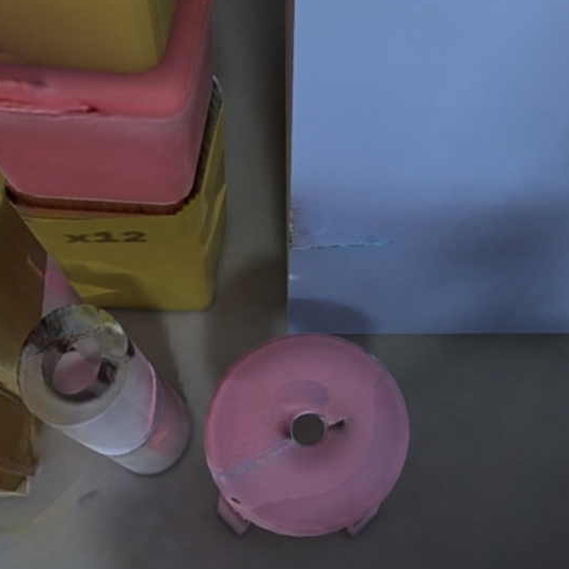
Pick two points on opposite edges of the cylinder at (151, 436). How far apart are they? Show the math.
Real size ≈ 12.0 cm
Edges: (134, 471), (175, 391)
Apparent size = √((175 − 134)² + (471 − 391)²) = 90 px
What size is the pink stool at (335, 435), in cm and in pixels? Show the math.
Real size ≈ 22.3 cm
Edges: (203, 435), (408, 435)
Apparent size = 408 − 203 = 205 px
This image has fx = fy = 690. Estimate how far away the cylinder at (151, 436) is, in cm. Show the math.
Depth = focal length × real size ÷ apparent size = 690 × 12.0 ÷ 90 = 92.0 cm
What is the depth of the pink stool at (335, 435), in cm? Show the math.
Depth = focal length × real size ÷ apparent size = 690 × 22.3 ÷ 205 = 75.1 cm
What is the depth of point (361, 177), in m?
0.610
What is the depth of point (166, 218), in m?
0.707
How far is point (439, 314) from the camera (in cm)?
97.6
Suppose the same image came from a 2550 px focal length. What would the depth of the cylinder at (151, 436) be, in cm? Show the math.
Depth = focal length × real size ÷ apparent size = 2550 × 12.0 ÷ 90 = 340.0 cm
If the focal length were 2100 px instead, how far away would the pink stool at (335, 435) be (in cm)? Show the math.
Depth = focal length × real size ÷ apparent size = 2100 × 22.3 ÷ 205 = 228.4 cm
